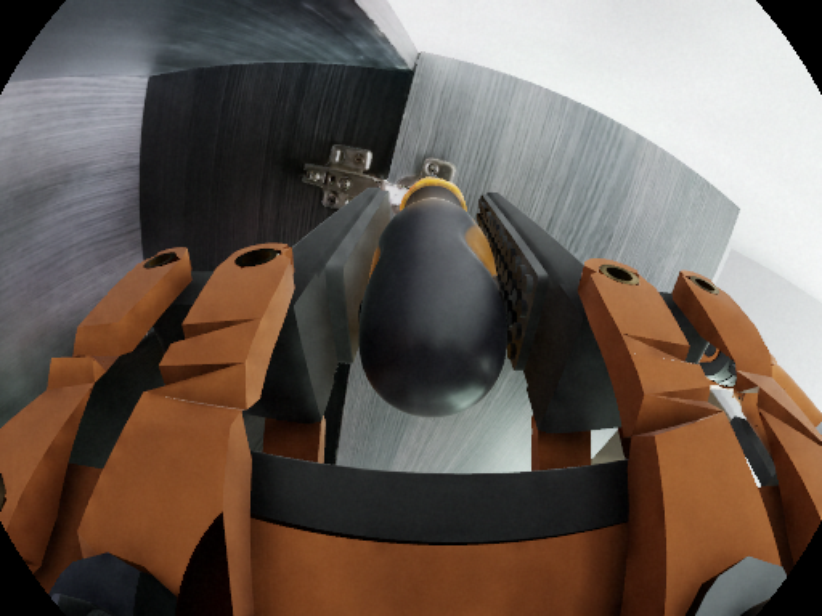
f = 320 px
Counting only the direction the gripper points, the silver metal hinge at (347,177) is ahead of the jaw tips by 106 millimeters.
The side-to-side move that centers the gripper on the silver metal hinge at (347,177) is 55 millimeters to the left.
